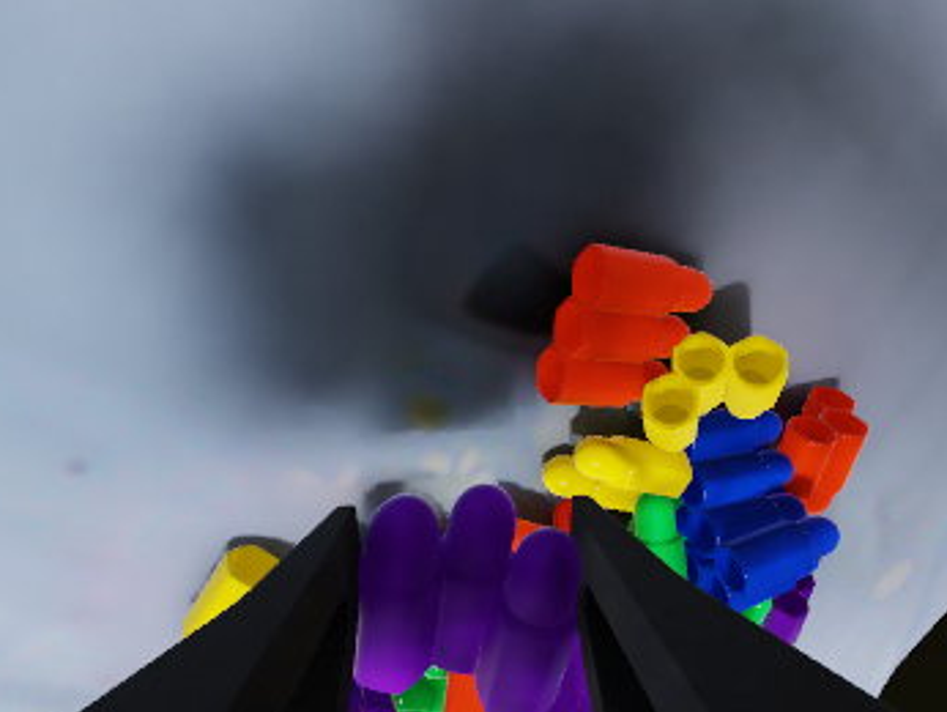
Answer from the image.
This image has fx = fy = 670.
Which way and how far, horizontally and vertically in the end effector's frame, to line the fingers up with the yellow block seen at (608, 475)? The sideways and vertical offset from the gripper's axis to the yellow block seen at (608, 475) is 3.9 cm to the right and 3.4 cm down.
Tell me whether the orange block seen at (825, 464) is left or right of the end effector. Easy: right.
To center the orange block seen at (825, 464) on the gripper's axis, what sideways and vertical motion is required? Shift 11.4 cm to the right and 4.9 cm down.
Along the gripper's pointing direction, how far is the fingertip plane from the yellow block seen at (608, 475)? 5.6 cm.
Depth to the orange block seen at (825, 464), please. That's 21.3 cm.
